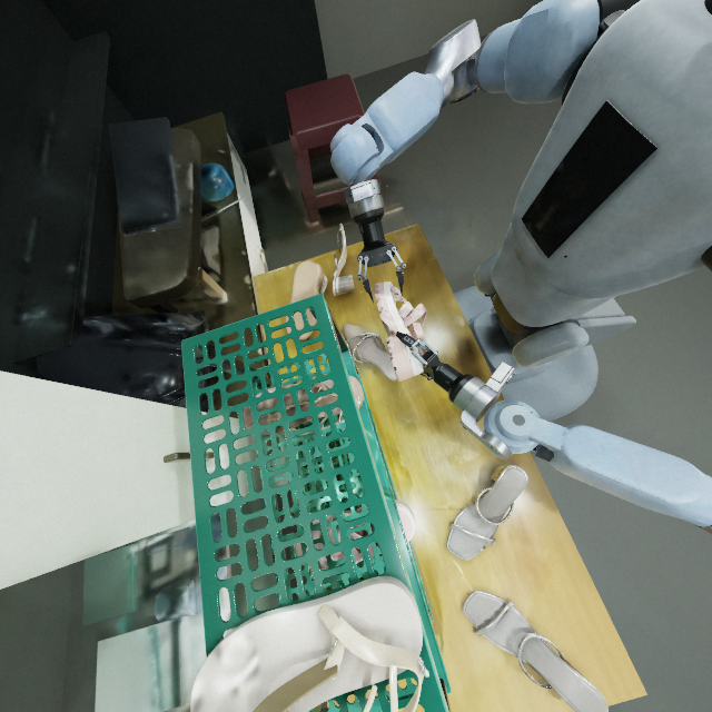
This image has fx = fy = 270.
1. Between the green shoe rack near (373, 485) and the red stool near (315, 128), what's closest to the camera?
the green shoe rack
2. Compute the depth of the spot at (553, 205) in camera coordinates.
0.350 metres
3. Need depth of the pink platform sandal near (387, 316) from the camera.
0.645 metres
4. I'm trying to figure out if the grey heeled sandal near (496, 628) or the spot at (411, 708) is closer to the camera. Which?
the spot at (411, 708)
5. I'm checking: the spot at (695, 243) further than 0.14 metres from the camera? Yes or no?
yes
